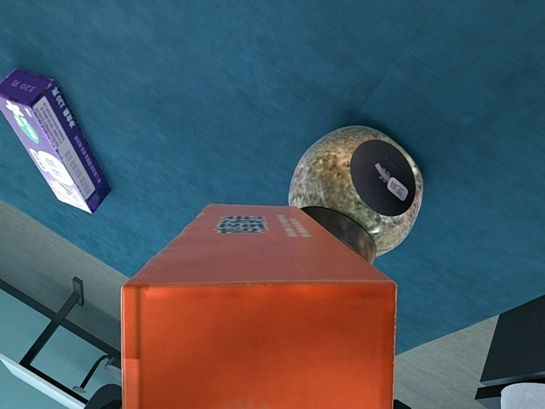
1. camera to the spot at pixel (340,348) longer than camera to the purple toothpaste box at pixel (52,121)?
No
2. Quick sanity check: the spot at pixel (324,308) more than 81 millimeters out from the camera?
Yes
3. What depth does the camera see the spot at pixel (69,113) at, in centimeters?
Roughly 61 centimeters
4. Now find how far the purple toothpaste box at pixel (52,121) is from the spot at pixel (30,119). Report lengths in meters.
Roughly 0.02 meters
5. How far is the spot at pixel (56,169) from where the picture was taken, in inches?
Roughly 26 inches
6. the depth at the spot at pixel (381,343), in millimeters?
Roughly 106 millimeters
